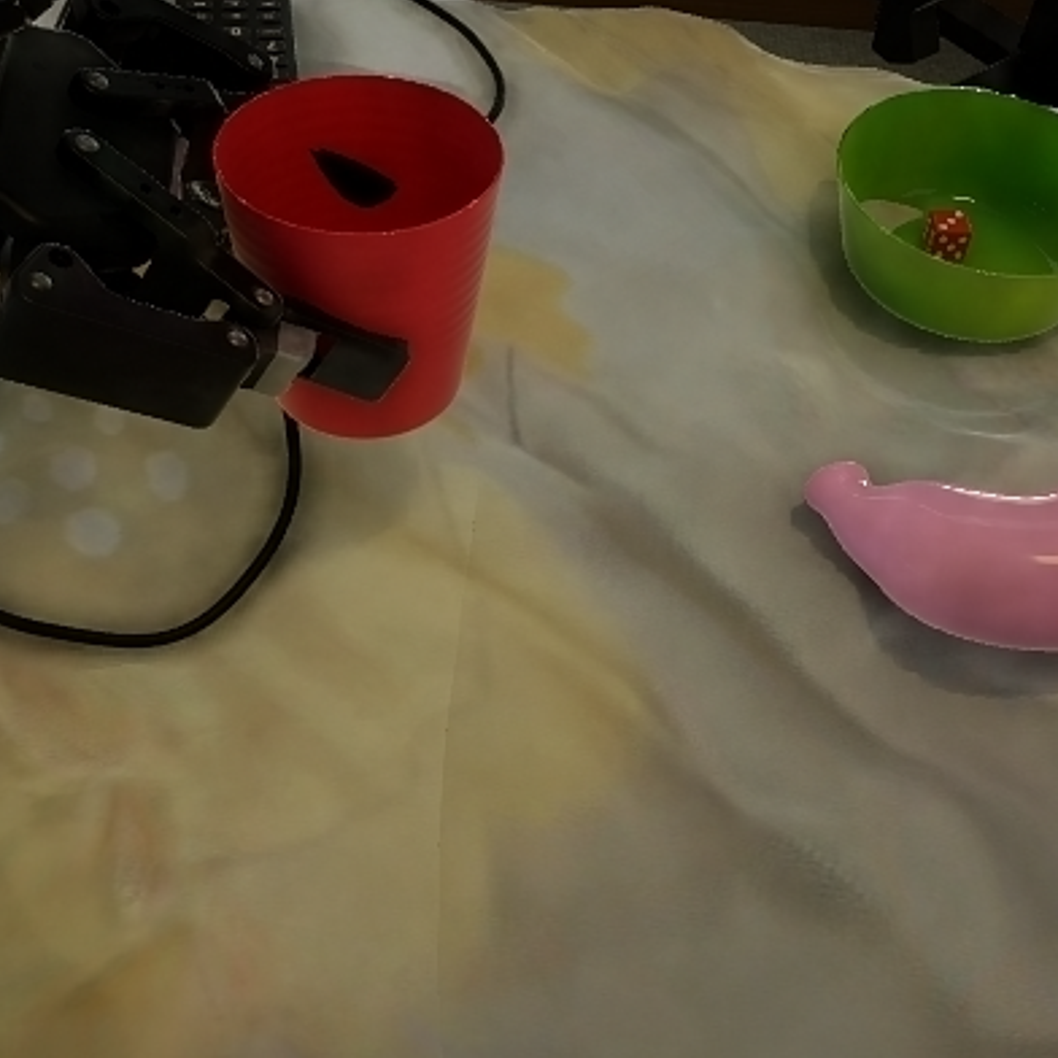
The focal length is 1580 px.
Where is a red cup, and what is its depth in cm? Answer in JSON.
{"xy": [360, 282], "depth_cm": 40.4}
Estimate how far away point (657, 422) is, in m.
0.548
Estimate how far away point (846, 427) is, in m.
0.559
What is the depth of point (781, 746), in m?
0.473
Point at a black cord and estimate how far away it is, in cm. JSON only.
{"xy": [228, 603], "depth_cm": 49.0}
